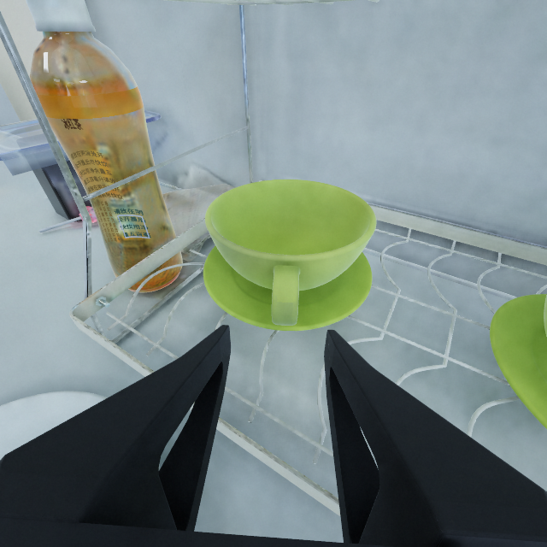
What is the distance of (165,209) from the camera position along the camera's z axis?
0.827 feet

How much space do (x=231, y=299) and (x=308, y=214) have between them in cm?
9.8

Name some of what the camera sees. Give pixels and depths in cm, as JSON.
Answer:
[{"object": "green cup", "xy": [295, 241], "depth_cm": 23.1}]

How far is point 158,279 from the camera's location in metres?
0.265

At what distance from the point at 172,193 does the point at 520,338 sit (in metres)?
0.390

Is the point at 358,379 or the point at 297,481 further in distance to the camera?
the point at 297,481

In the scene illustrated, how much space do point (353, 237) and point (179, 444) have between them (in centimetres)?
15.9

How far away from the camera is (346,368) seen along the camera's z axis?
8.0 cm

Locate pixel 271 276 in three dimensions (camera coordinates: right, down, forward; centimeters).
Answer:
(-0.1, 0.2, 15.8)

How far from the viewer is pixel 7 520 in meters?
0.036

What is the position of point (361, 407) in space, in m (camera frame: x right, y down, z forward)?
(0.021, 0.032, 0.068)

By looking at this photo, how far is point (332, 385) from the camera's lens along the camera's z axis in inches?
3.99

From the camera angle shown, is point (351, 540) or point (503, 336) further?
point (503, 336)

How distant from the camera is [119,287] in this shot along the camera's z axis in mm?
211

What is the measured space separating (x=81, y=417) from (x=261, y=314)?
0.128 m

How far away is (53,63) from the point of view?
163 mm

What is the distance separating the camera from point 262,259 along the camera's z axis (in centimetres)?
14.7

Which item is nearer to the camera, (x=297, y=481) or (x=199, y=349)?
(x=199, y=349)
